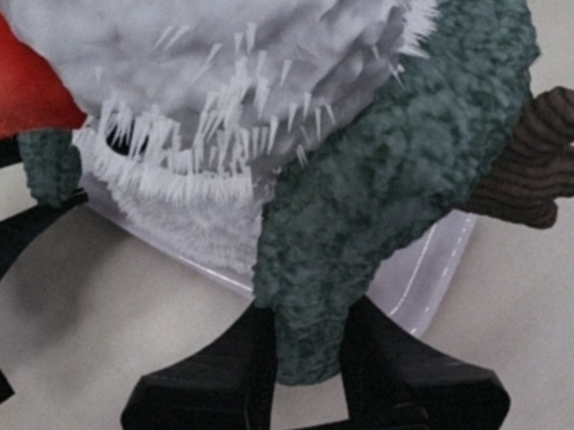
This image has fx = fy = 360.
Depth estimate for the plush snowman seen at (88, 47), please. Report lengths in mm.
37
From the camera's point of view, is point (495, 152) or point (258, 212) farther away?
point (258, 212)
hey which is further back, point (345, 163) or point (53, 266)
point (53, 266)
Depth order question: does point (28, 351) come after point (406, 149) going away from the camera? True or false?
True
Tell me if point (274, 113) is nearer to the camera than 100 mm. True or false?
True
How far is point (274, 113) to the plush snowman seen at (88, 47)? Report lengths in mm.
26
dist point (495, 152) to point (258, 212)? Report lengths in mm.
66
